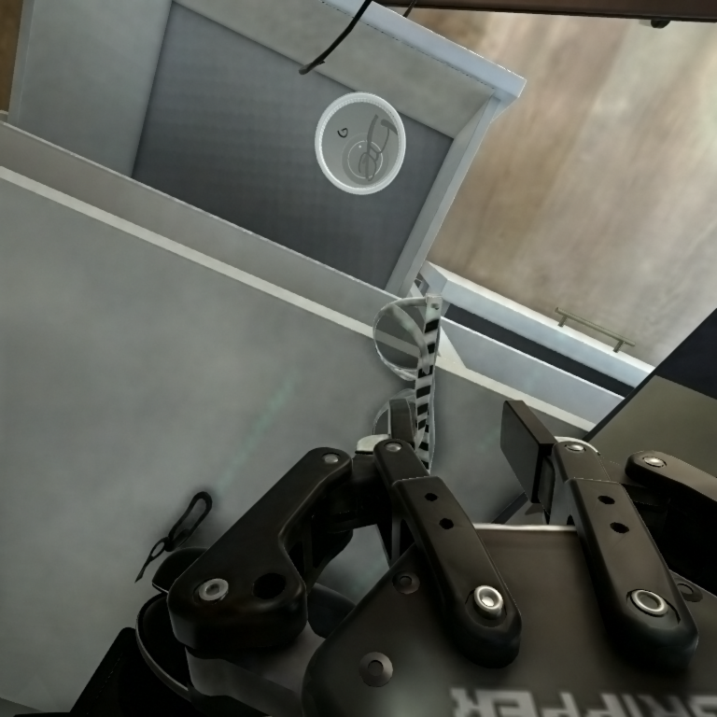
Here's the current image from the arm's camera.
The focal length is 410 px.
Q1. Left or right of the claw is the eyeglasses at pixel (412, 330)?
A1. left

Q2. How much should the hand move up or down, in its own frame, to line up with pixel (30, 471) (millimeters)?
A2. 96 millimeters down

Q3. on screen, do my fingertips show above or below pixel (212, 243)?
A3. below

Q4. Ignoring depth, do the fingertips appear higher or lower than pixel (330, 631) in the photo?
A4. higher

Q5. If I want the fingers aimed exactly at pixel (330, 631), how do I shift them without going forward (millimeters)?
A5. 59 millimeters left, then 178 millimeters down

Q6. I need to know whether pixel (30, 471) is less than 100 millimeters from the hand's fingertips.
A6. no

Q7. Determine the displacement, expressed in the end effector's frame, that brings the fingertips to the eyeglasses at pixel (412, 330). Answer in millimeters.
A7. 12 millimeters left, then 18 millimeters up, then 71 millimeters forward

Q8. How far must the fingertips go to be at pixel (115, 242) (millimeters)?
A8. 218 millimeters

